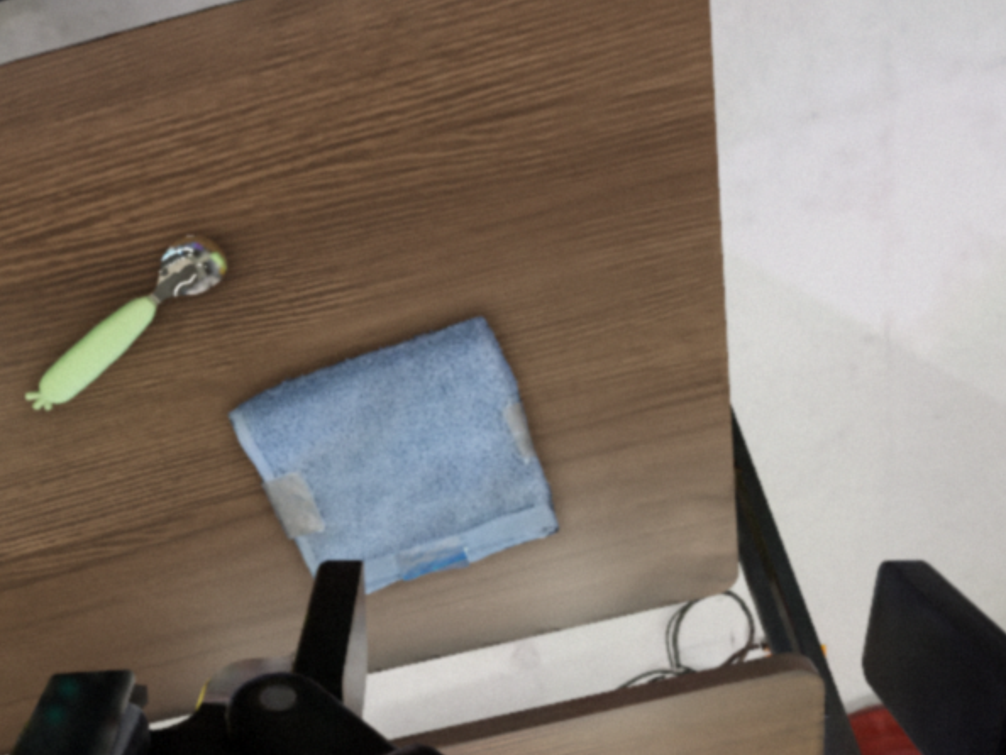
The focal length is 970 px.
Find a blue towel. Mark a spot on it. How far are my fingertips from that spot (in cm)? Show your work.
Where the fingertips would meet: at (599, 578), depth ≈ 17.0 cm
Blue towel: at (422, 471), depth ≈ 61.5 cm
Ahead = object depth − fingertip depth = 61.5 − 17.0 = 44.5 cm
Right of the fingertips ≈ -1.7 cm
Down from the fingertips ≈ -2.5 cm
Distance = √(ahead² + right² + down²) = √(44.5² + (-1.7)² + (-2.5)²) = 44.6 cm
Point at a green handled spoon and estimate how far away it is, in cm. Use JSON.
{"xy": [176, 273], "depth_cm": 53.8}
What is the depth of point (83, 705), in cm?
10.7
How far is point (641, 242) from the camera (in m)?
0.554
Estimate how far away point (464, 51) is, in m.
0.493
